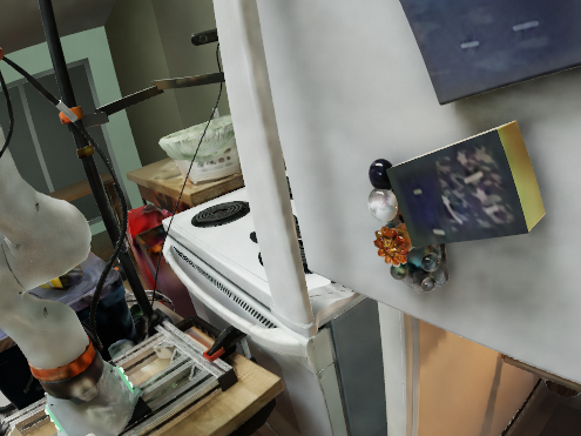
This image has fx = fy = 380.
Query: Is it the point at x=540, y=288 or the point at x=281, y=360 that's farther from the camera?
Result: the point at x=281, y=360
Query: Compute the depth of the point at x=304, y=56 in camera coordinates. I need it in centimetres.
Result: ~17.1cm
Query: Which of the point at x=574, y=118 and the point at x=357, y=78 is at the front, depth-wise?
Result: the point at x=574, y=118
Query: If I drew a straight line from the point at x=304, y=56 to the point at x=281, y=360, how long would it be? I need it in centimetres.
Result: ~65.6cm
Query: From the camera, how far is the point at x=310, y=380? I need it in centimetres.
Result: ~62.6cm
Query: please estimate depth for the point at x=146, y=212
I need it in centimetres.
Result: ~162.9cm
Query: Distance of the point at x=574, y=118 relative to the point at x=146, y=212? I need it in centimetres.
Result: ~171.1cm
